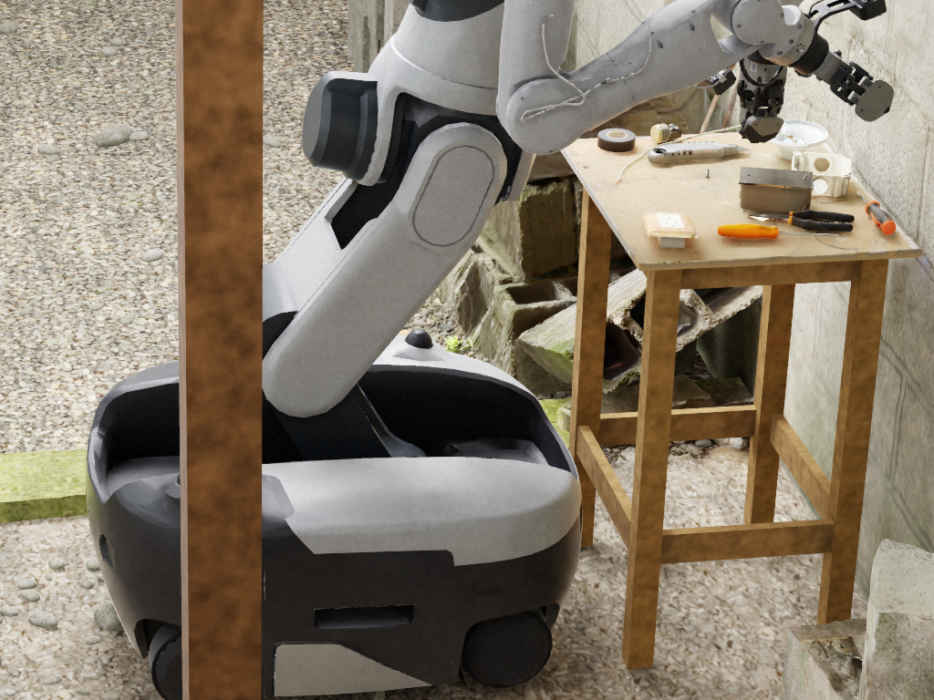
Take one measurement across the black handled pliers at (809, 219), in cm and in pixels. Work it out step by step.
Actual size ~ 15.0 cm
Edge pixels: (748, 216), (849, 222)
Apparent size = sqrt((849 - 748)**2 + (222 - 216)**2) = 101 px
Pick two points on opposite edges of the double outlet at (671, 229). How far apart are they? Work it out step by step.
Actual size ~ 7.3 cm
Edge pixels: (645, 228), (696, 231)
Apparent size = sqrt((696 - 645)**2 + (231 - 228)**2) = 51 px
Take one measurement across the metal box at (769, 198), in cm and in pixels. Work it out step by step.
Actual size ~ 10.5 cm
Edge pixels: (739, 196), (810, 201)
Apparent size = sqrt((810 - 739)**2 + (201 - 196)**2) = 71 px
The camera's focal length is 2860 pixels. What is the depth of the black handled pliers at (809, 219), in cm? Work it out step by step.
Distance = focal length * actual size / apparent size = 2860 * 15.0 / 101 = 424.8 cm
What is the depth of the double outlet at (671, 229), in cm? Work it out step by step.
Distance = focal length * actual size / apparent size = 2860 * 7.3 / 51 = 409.4 cm
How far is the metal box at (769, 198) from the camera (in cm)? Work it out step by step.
Distance = focal length * actual size / apparent size = 2860 * 10.5 / 71 = 423.0 cm
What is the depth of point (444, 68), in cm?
402.5
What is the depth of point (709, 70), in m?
3.850
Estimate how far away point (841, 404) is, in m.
4.308
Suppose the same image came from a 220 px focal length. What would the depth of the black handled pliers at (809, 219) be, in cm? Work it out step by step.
Distance = focal length * actual size / apparent size = 220 * 15.0 / 101 = 32.7 cm
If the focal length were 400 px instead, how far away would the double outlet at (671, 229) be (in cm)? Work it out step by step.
Distance = focal length * actual size / apparent size = 400 * 7.3 / 51 = 57.3 cm
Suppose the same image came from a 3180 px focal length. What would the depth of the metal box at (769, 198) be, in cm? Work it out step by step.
Distance = focal length * actual size / apparent size = 3180 * 10.5 / 71 = 470.3 cm
